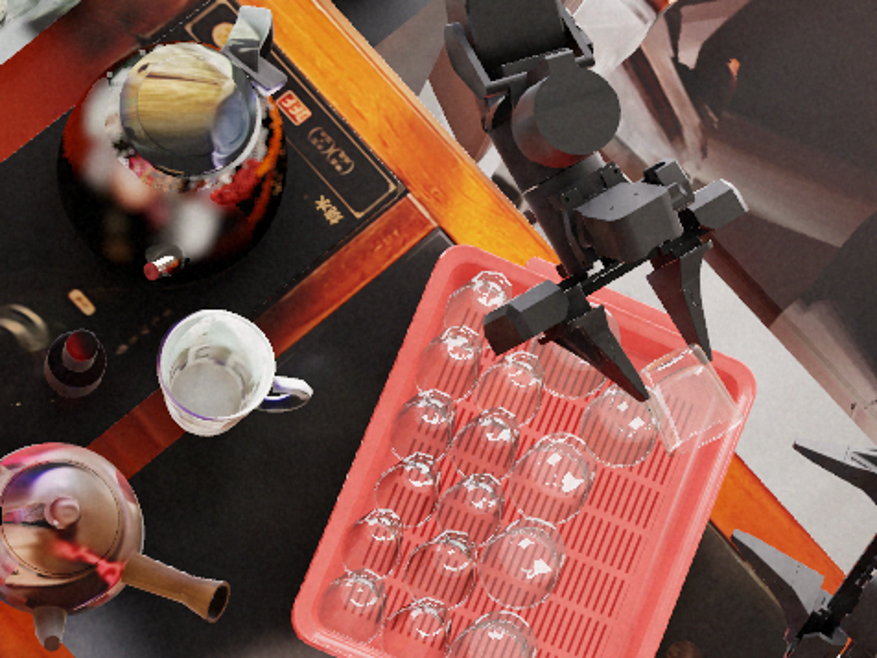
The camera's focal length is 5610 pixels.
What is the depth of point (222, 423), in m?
3.76
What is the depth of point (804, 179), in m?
4.31
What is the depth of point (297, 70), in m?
3.93
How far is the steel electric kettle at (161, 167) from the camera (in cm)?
396.3
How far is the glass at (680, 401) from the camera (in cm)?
366.8
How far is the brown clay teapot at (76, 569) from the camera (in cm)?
376.5
